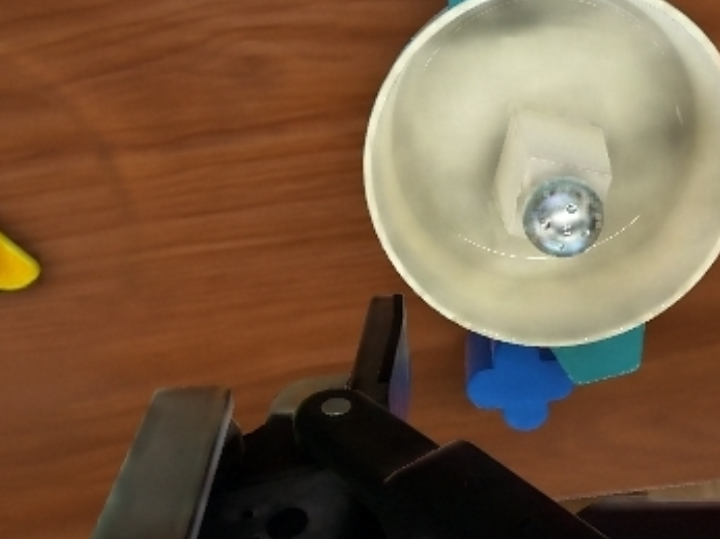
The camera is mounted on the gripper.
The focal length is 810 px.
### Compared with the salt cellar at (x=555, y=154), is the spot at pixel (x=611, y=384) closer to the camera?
No

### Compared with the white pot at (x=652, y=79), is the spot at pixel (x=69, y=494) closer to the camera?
No

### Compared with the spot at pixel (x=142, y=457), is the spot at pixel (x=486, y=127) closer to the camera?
No

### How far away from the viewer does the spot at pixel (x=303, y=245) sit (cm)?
Its depth is about 34.6 cm.

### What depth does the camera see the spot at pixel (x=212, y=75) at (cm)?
The camera is 32.3 cm from the spot at pixel (x=212, y=75).

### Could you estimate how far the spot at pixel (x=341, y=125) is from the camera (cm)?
32.4 cm from the camera.

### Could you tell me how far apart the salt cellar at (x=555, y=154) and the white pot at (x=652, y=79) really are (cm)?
My estimate is 6.7 cm.

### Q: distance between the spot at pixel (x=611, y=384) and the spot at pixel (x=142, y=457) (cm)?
approx 28.8 cm

